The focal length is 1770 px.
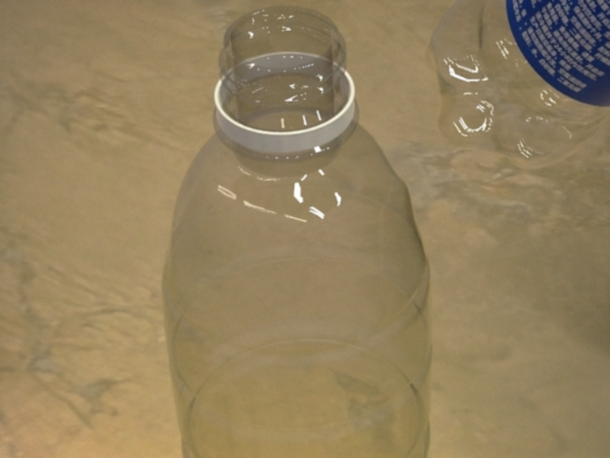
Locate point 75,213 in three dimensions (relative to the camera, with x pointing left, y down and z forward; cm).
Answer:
(8.5, -0.6, 65.4)

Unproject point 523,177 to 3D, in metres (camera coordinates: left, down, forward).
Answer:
(-0.081, -0.019, 0.660)

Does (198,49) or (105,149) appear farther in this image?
(198,49)

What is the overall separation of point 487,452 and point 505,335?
0.053m

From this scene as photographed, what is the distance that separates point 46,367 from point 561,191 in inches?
7.89

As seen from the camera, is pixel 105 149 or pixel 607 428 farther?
pixel 105 149

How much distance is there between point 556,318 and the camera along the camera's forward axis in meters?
0.603

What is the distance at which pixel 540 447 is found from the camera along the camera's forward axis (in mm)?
559

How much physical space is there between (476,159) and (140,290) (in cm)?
14.0

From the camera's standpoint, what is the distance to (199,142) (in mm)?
683

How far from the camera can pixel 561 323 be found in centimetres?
60.1

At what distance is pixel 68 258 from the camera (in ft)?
2.083

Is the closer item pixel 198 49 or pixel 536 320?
pixel 536 320

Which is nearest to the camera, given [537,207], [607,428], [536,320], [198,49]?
[607,428]

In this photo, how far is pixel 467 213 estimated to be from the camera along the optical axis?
64.6 centimetres

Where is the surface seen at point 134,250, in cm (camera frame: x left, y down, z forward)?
(6.1, 0.8, 63.7)

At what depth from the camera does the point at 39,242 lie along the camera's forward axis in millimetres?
642

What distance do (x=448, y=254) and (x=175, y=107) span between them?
0.137 meters

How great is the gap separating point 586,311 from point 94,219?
18.2cm

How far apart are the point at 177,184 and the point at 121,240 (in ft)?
0.119

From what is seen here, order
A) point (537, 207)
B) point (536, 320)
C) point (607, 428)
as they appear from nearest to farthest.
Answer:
point (607, 428) < point (536, 320) < point (537, 207)

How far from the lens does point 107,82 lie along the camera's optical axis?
71.5 centimetres

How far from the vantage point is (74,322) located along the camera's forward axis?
0.610 metres
